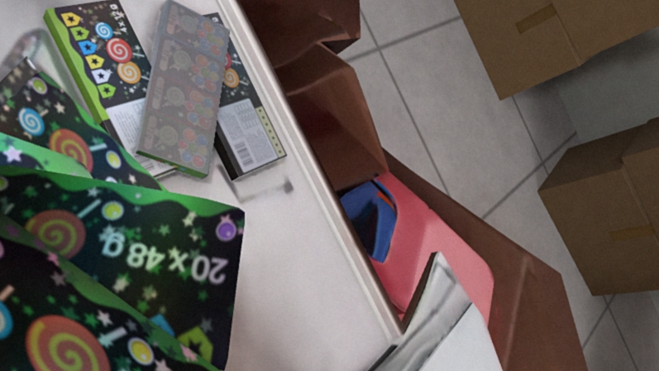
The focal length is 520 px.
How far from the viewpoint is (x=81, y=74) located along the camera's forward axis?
497 millimetres

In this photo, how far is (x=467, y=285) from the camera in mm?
1248

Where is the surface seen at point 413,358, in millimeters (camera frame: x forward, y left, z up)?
(676, -108, -224)

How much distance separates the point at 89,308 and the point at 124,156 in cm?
21.0

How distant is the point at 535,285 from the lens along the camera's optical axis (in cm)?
151.2

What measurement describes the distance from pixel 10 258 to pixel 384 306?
1.653 feet

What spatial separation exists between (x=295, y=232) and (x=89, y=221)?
1.130ft

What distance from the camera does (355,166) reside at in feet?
3.553

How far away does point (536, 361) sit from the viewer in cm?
138.0

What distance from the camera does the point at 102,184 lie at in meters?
0.334

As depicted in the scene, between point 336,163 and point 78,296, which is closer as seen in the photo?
point 78,296

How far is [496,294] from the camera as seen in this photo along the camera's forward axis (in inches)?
55.20

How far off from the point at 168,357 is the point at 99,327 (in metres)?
0.047

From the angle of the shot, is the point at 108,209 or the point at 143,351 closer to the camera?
the point at 143,351

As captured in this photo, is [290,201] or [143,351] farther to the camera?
[290,201]

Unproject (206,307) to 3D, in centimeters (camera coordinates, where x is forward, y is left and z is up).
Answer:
(34.3, 8.4, -8.3)

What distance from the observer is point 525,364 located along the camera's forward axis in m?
1.348
